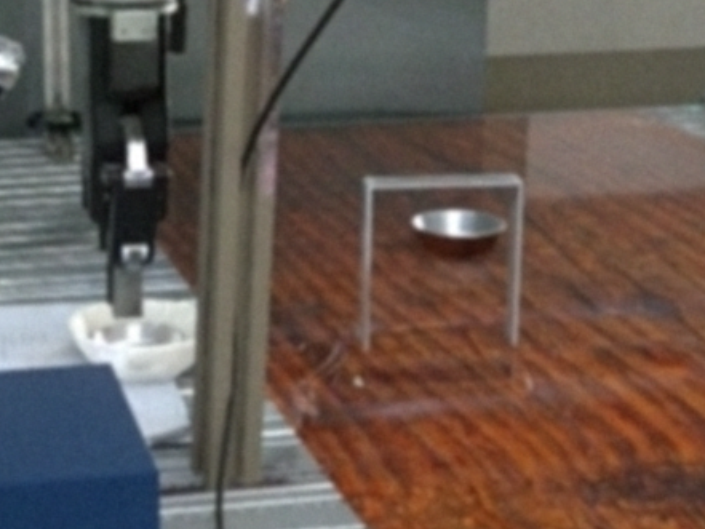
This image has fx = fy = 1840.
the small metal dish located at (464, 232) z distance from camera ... 1.5 metres.
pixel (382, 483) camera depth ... 1.0 metres.
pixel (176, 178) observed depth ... 1.7 metres.
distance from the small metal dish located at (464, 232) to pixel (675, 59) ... 1.1 metres.
